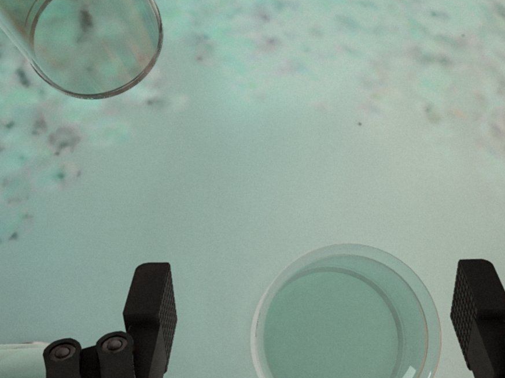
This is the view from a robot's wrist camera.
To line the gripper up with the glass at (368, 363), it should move 2 centimeters to the right and 3 centimeters down.
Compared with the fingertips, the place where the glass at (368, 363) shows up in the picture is lower.
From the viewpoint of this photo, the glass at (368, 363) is 18 centimeters away.
